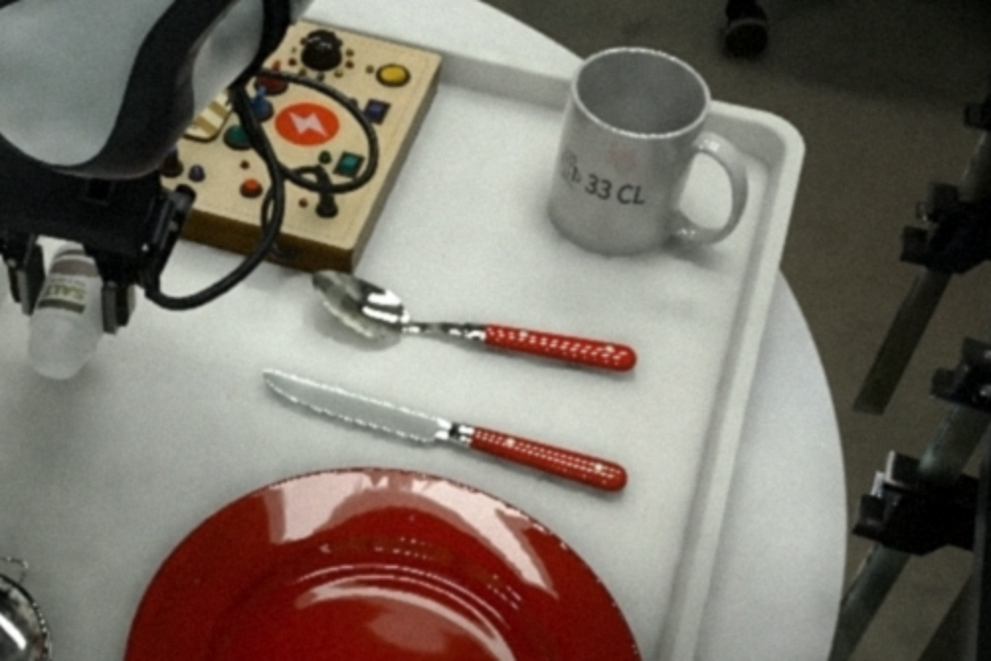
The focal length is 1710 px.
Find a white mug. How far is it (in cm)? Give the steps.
Position in the image: (618, 190)
Edge pixels: (634, 255), (676, 59)
Size in the image = √((676 - 634)² + (255 - 59)²) = 200 px
Real size ≈ 11.8 cm
Depth = focal length × real size / size in the image = 1710 × 11.8 / 200 = 100.9 cm
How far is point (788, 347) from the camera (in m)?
1.016
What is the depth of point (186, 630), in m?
0.854
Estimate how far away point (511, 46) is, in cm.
117.9
